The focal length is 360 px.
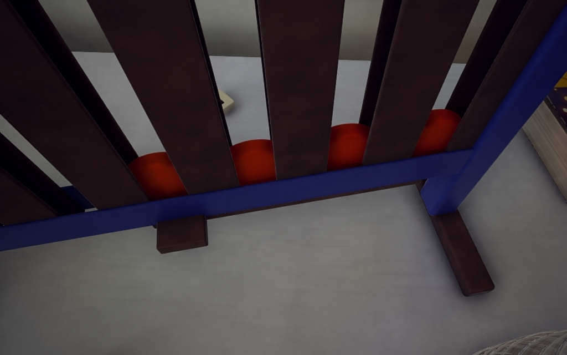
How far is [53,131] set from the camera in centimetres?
10.0

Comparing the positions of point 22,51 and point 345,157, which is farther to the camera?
point 345,157

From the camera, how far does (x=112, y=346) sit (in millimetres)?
175

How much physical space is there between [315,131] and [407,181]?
2.36 inches

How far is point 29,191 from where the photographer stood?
0.12 m

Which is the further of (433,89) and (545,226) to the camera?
(545,226)

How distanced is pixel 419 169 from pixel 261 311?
102mm

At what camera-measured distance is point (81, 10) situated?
1.070ft

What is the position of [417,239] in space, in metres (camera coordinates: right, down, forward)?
(0.074, 0.034, 0.198)

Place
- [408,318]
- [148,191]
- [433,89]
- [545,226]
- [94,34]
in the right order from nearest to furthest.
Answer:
1. [433,89]
2. [148,191]
3. [408,318]
4. [545,226]
5. [94,34]

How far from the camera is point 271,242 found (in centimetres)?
20.1

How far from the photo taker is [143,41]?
8.3cm

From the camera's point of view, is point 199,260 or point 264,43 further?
point 199,260

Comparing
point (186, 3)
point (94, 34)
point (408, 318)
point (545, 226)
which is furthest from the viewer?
point (94, 34)

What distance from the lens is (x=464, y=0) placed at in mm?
88

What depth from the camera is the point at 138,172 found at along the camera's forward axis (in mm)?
128

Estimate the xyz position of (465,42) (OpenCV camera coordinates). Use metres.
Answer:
(0.156, -0.115, 0.309)

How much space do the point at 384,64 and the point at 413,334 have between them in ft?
0.42

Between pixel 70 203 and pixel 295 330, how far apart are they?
11.6 cm

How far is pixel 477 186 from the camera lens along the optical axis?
21.4 centimetres

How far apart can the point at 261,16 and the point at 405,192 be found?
15.9cm

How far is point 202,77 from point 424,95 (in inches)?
2.71

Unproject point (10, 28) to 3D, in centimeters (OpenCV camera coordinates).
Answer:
(-5.7, -3.1, 7.5)
